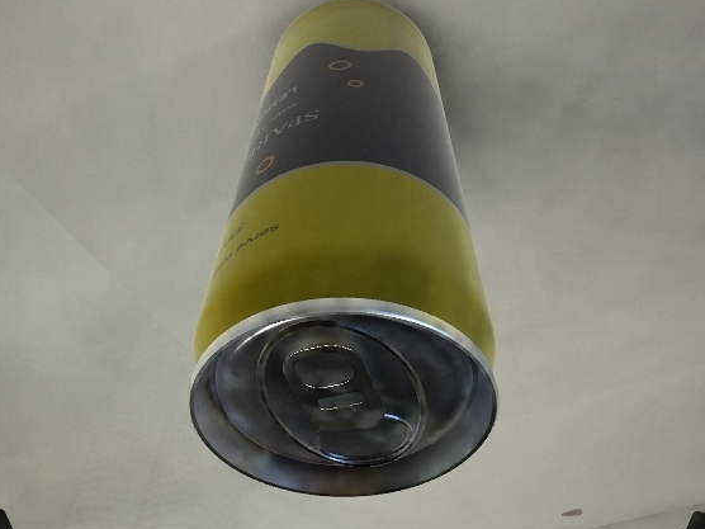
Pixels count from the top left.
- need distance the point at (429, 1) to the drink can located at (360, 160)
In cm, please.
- 11.0 centimetres
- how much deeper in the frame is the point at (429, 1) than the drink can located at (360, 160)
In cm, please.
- 8.3 centimetres
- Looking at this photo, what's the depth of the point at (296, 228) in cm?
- 10.4 centimetres
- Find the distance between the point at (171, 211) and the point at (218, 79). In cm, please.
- 6.5 centimetres
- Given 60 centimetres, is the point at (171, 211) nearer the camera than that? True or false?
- True
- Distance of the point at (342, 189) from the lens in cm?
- 11.1 centimetres
